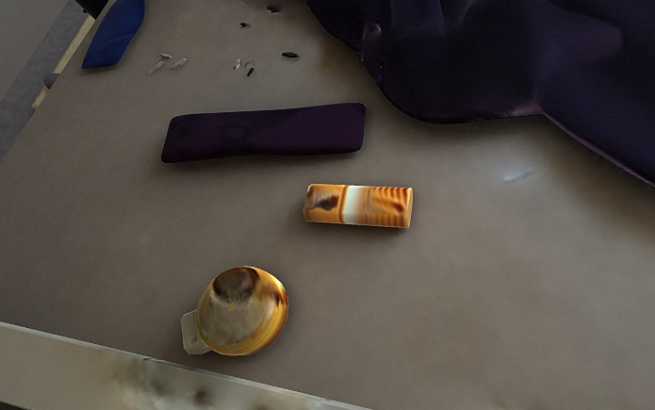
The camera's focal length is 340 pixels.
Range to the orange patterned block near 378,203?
The distance between the lens and the orange patterned block near 378,203 is 30 centimeters.
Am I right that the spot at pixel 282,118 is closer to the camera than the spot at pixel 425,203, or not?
no
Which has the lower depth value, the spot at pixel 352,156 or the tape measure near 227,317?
Looking at the spot at pixel 352,156 and the tape measure near 227,317, the camera sits closer to the tape measure near 227,317.
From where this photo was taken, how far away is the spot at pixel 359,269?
Seen from the camera, the spot at pixel 359,269 lies at a depth of 31 centimeters.
